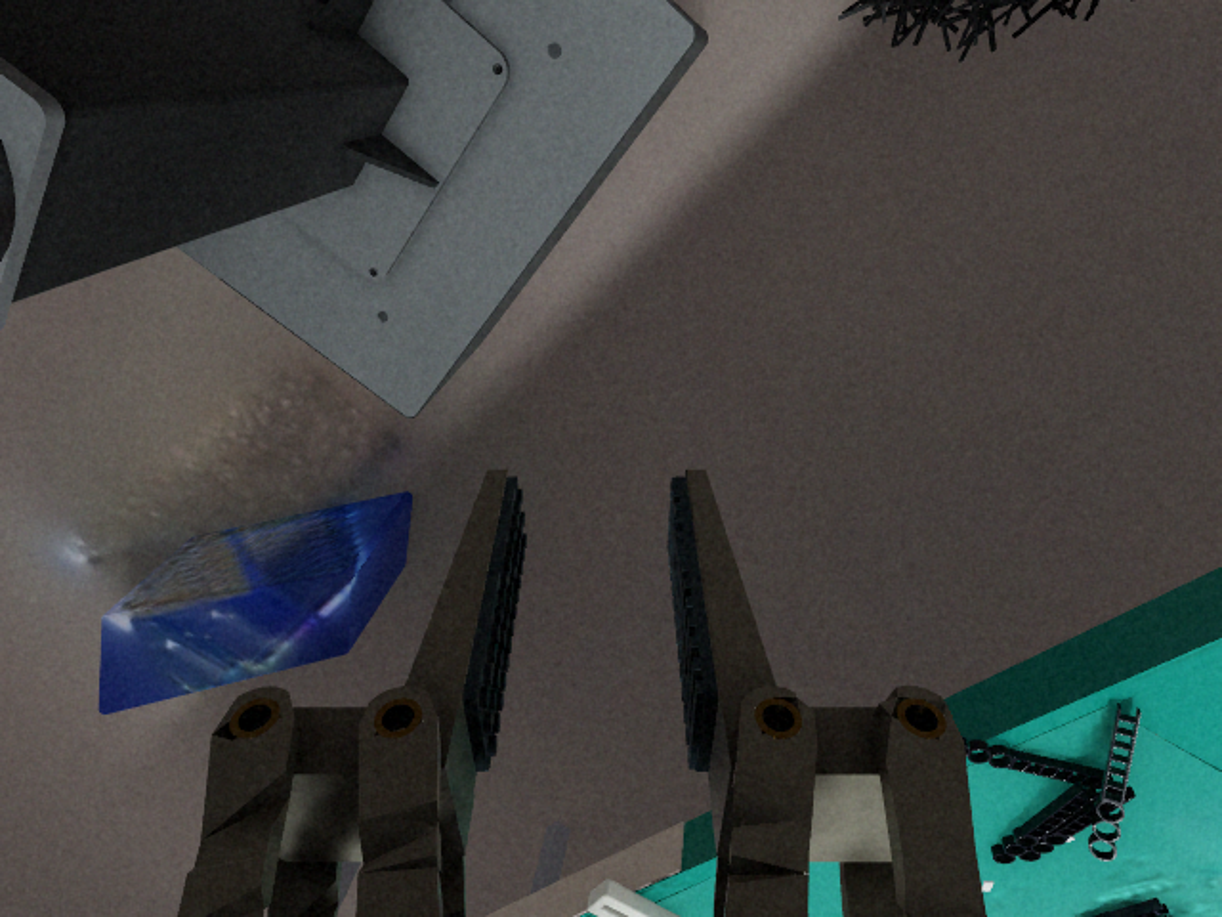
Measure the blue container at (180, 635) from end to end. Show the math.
True size: about 51.6 cm
Endpoints: (101, 637), (406, 561)
Apparent size = sqrt((406 - 101)^2 + (637 - 561)^2) = 314 px
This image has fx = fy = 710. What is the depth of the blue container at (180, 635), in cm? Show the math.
Depth = focal length * true size / apparent size = 710 * 51.6 / 314 = 116.7 cm
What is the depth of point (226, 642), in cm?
116.7
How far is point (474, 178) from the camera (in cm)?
67.7
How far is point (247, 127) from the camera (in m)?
0.45
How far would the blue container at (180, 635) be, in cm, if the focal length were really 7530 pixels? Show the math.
Depth = focal length * true size / apparent size = 7530 * 51.6 / 314 = 1237.4 cm
